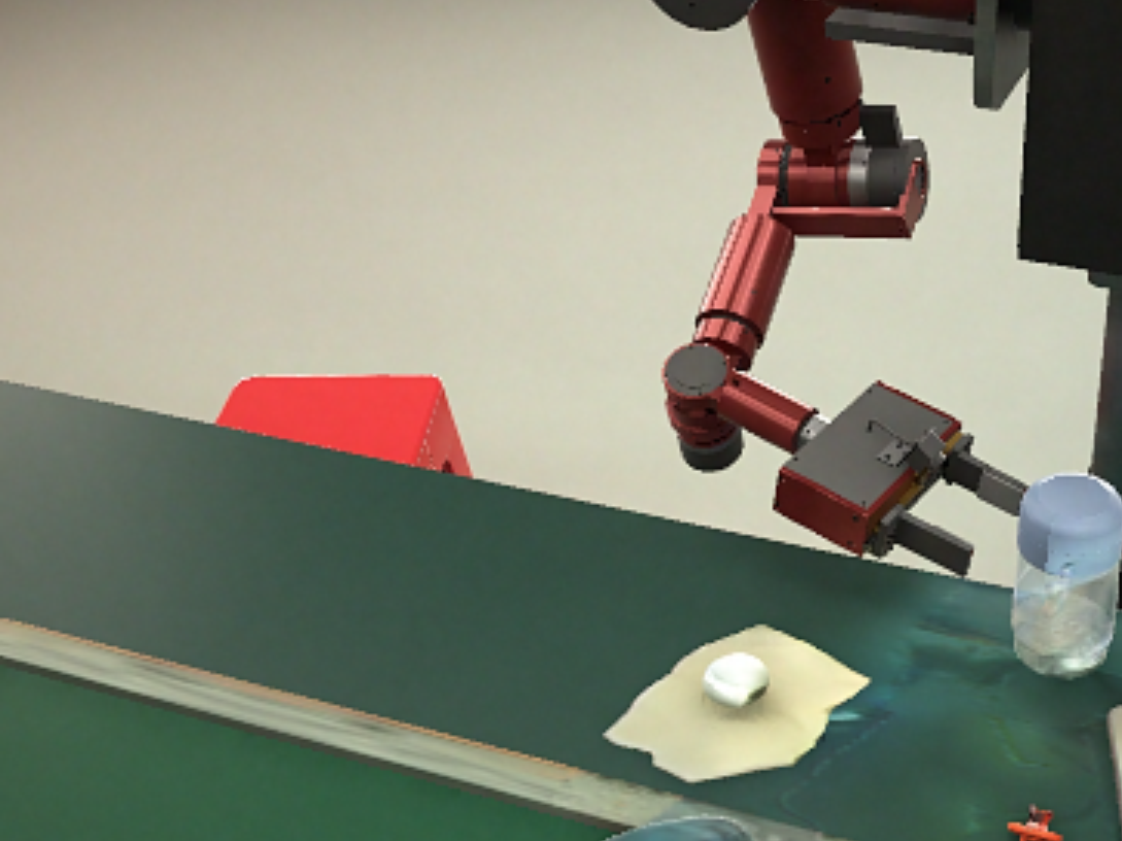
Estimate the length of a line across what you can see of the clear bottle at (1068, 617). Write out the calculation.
Physical span ≈ 7.7 cm
Edge pixels: (1014, 611), (1115, 624)
Span in the image = √((1115 - 1014)² + (624 - 611)²) = 102 px
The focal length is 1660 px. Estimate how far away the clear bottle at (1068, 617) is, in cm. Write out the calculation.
Distance from the camera = focal length · physical span / span in the image = 1660 · 7.7 / 102 = 125.3 cm
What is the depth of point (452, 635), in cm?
133.7
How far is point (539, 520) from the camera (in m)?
1.460
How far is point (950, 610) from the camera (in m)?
1.348
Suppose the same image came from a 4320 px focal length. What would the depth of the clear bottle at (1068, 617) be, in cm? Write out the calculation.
Distance from the camera = focal length · physical span / span in the image = 4320 · 7.7 / 102 = 326.1 cm
